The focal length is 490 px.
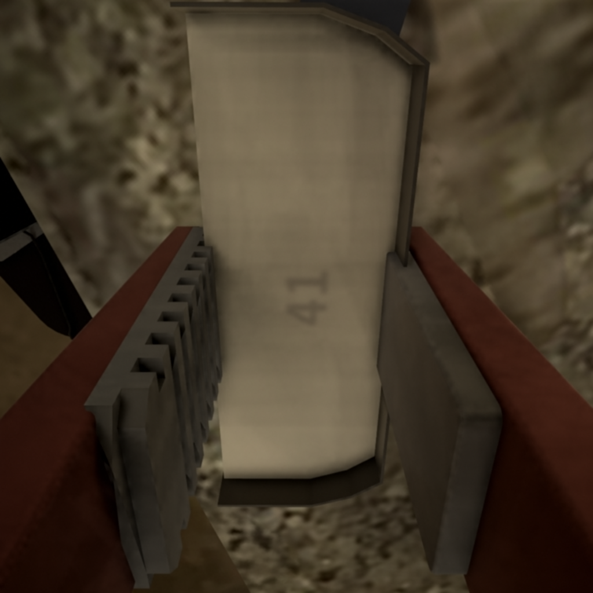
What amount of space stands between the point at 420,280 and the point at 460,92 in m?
0.08

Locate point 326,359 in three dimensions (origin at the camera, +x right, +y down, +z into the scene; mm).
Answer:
(4, 9, 71)

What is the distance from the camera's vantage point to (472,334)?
1.70 inches

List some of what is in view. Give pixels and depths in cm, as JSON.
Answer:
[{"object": "pale insert block", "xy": [262, 73], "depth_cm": 5.4}]

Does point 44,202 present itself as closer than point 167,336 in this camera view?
No

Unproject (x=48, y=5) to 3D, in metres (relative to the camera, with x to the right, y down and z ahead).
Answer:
(-0.057, -0.067, 0.112)

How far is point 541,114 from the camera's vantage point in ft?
0.40

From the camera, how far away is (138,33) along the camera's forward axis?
0.11 m

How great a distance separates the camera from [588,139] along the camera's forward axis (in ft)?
0.40

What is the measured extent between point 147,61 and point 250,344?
0.276 feet

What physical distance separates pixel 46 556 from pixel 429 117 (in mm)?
120

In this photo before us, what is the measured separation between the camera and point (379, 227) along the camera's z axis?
2.44 inches

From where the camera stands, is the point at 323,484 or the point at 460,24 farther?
the point at 460,24

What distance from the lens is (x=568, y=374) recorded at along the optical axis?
0.493 ft

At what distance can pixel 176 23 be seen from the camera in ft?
0.37

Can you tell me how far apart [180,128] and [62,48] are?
32 mm

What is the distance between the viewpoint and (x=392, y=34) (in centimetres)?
4.8

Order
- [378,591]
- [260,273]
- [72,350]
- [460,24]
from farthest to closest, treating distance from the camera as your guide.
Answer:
[378,591] → [460,24] → [260,273] → [72,350]
